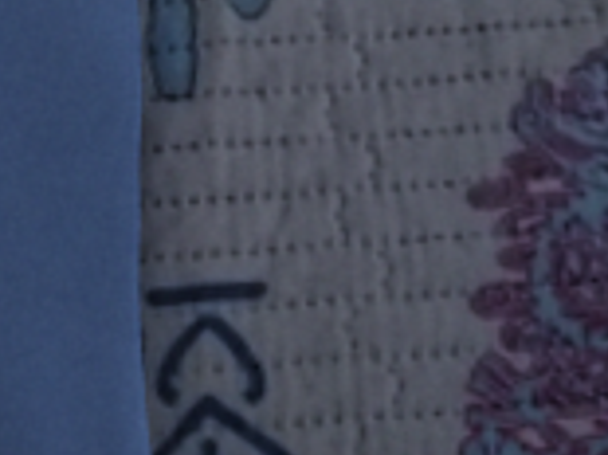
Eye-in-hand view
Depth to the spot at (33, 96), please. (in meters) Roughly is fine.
0.18
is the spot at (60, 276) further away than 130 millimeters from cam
Yes.
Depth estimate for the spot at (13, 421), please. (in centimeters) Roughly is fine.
16
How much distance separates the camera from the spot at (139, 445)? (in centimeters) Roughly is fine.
16
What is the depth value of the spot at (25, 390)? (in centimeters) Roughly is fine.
16
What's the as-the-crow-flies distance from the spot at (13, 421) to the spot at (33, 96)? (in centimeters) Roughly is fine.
7
